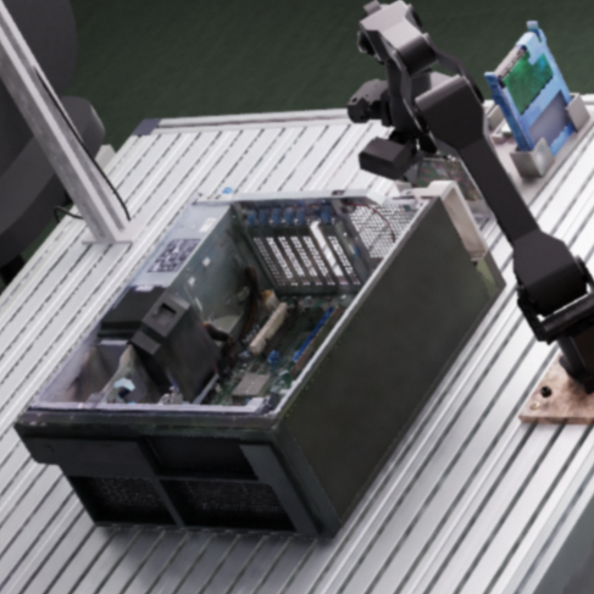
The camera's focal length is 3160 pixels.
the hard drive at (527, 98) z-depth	4.10 m
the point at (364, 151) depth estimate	4.06 m
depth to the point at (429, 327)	3.85 m
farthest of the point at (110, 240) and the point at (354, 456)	the point at (110, 240)
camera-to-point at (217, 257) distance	4.06 m
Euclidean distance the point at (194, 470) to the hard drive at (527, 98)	0.72 m
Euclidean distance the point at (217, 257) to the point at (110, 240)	0.47 m
